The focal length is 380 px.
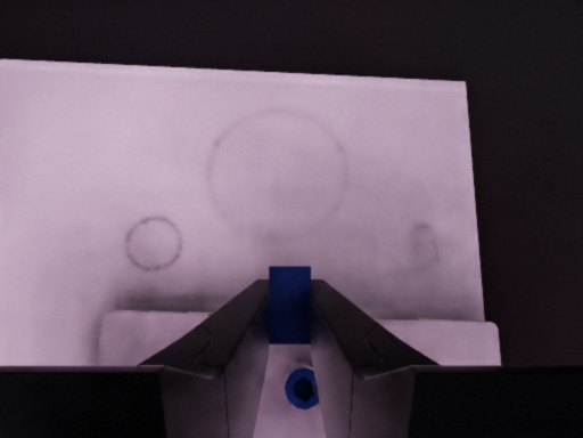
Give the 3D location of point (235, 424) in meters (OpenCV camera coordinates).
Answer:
(-0.010, 0.038, 0.070)

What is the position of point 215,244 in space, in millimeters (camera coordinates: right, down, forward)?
(-32, 11, 164)

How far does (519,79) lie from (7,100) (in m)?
0.25

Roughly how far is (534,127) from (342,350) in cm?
17.7

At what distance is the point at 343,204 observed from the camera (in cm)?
17.0

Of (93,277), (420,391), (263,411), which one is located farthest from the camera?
(93,277)

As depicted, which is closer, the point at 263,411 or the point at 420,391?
the point at 420,391

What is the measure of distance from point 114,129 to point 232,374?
0.473 ft

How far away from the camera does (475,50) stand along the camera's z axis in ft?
0.65

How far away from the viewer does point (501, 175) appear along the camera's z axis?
182mm

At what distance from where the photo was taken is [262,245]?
164 mm

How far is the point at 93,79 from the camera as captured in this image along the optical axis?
0.586 feet

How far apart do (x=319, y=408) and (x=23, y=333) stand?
120mm

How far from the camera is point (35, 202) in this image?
165 millimetres

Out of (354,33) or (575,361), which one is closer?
(575,361)

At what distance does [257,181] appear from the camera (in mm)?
170

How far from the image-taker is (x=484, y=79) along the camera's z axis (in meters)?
0.19
